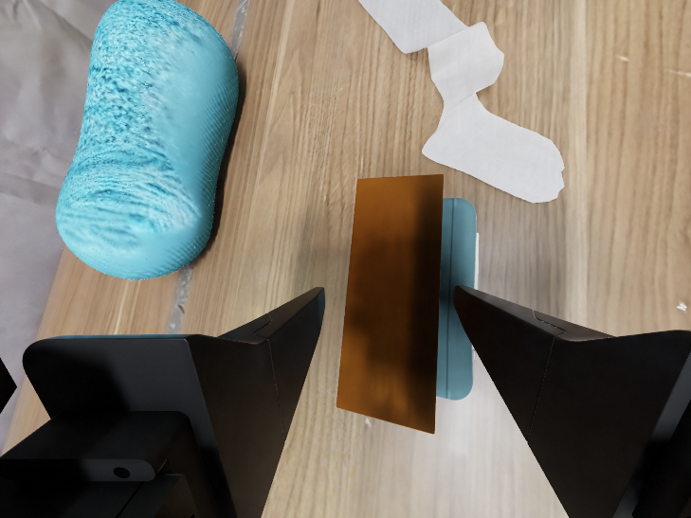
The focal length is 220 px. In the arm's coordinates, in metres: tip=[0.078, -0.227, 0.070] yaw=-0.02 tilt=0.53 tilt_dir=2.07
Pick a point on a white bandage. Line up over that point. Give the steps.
White bandage: pixel (536, 167)
Spot straight below the gripper: (396, 294)
Error right in the picture ≈ 0.097 m
Error up in the picture ≈ 0.088 m
Picture right, in the arm's axes = (cos(yaw), sin(yaw)) = (cos(-0.02), sin(-0.02)) = (1.000, -0.020)
Picture up, in the arm's axes = (-sin(yaw), cos(yaw)) = (0.020, 1.000)
Move = error right · picture right + error up · picture up = 0.097 · (1.000, -0.020) + 0.088 · (0.020, 1.000) = (0.099, 0.086) m
New position = tip + move = (0.078, -0.227) + (0.099, 0.086) = (0.177, -0.141) m
Distance to move = √(0.099² + 0.086²) = 0.131 m
Lined up already (within 0.02 m)? 0.131 ≥ 0.02, so no
